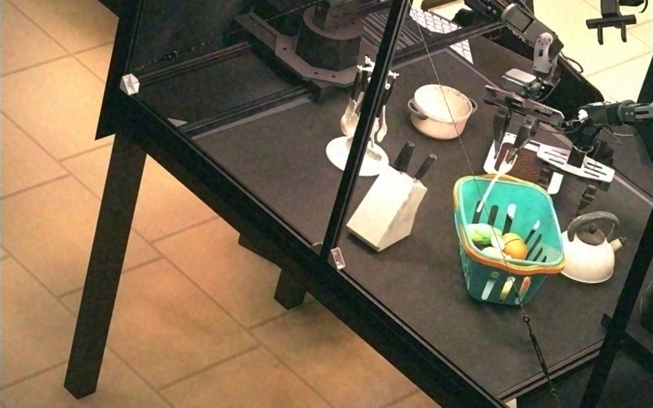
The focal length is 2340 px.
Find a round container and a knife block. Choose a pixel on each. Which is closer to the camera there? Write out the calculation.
Round container: pixel (432, 103), depth ≈ 468.0 cm
Knife block: pixel (380, 231), depth ≈ 424.6 cm
Compare the depths: 424.6 < 468.0
Closer to the camera: knife block
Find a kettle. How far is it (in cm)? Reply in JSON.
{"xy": [586, 236], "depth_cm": 431.8}
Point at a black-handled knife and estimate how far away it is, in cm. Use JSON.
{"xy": [421, 169], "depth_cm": 422.6}
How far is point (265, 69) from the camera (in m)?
4.676
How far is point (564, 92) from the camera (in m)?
5.986
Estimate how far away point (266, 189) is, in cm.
435.1
